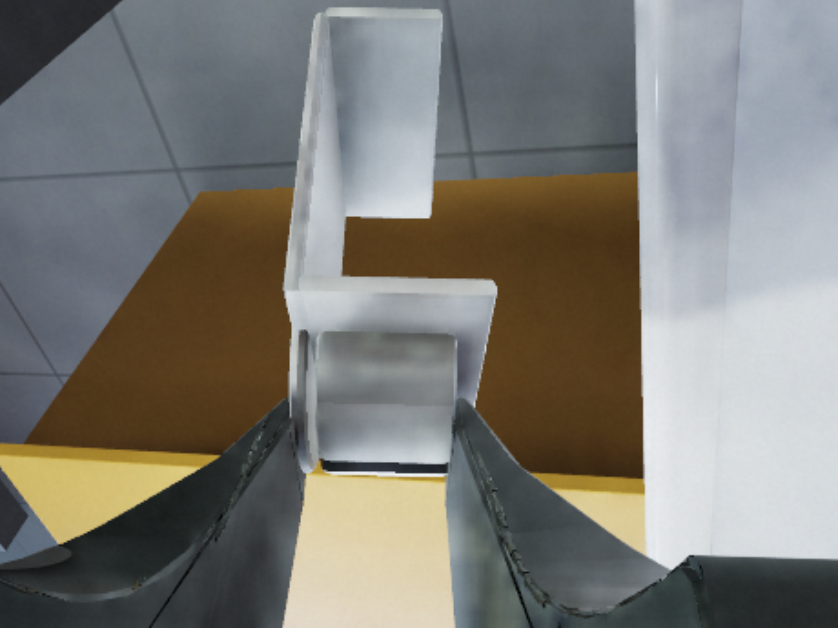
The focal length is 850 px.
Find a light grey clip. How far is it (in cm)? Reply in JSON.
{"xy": [370, 395], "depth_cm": 13.1}
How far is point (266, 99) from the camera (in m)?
1.653
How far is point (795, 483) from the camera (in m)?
0.163
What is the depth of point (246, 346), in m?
1.402
